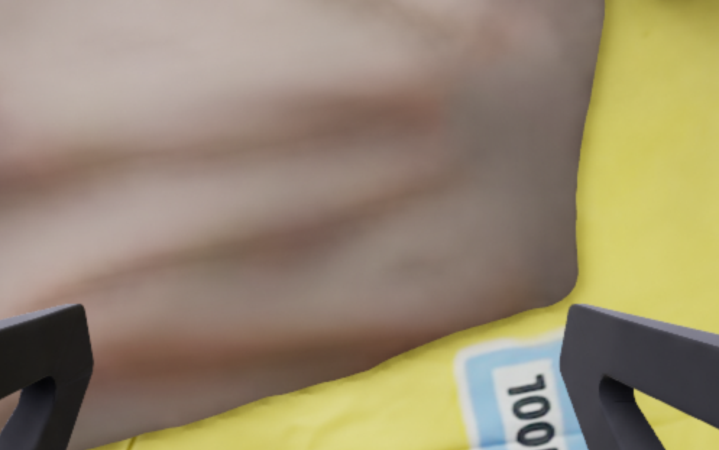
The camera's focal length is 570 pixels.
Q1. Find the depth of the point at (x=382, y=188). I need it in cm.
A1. Approximately 23.8 cm.

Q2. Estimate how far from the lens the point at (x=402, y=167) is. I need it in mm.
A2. That's 238 mm.

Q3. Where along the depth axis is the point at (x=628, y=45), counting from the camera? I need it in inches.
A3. Maybe 9.5 in.

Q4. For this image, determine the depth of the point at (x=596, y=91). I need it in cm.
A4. 24.4 cm from the camera.

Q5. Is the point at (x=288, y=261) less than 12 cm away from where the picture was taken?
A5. No.

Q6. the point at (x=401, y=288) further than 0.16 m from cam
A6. Yes.

